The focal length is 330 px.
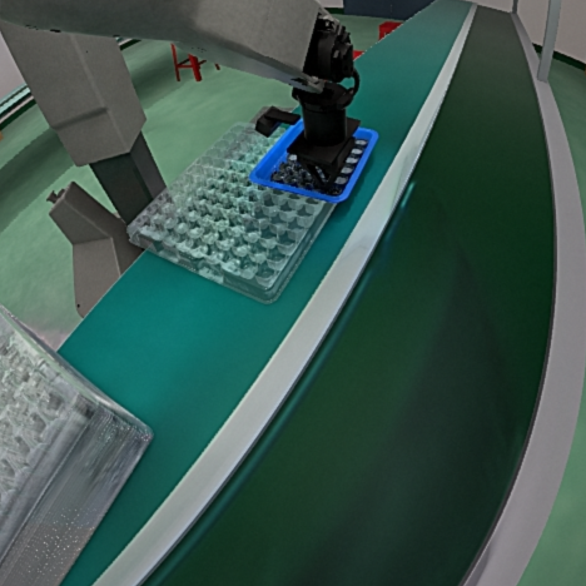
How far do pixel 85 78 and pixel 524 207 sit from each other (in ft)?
2.866

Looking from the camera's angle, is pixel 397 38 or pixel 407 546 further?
pixel 397 38

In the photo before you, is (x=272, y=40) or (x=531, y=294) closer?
(x=272, y=40)

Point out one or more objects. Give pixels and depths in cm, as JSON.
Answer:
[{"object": "blue tray", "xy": [267, 162], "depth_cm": 55.5}, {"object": "empty blister tray", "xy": [49, 443], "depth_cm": 20.6}]

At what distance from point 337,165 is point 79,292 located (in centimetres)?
89.4

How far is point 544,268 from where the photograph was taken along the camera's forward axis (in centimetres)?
44.8

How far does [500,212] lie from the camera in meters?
0.521

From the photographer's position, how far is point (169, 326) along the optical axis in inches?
17.65

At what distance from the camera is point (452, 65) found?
87.9 centimetres

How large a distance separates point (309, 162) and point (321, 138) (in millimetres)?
45

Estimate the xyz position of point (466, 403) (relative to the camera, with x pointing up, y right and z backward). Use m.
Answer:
(-0.140, 0.217, -0.364)

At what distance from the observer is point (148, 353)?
0.427m

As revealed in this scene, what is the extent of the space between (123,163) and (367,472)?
76.6cm

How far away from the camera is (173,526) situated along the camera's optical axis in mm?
301

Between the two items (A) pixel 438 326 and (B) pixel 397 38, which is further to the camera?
(B) pixel 397 38

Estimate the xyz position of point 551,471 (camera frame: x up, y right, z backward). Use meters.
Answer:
(-0.224, 0.321, -0.284)

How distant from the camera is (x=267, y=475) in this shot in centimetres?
34.6

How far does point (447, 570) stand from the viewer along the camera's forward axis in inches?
10.15
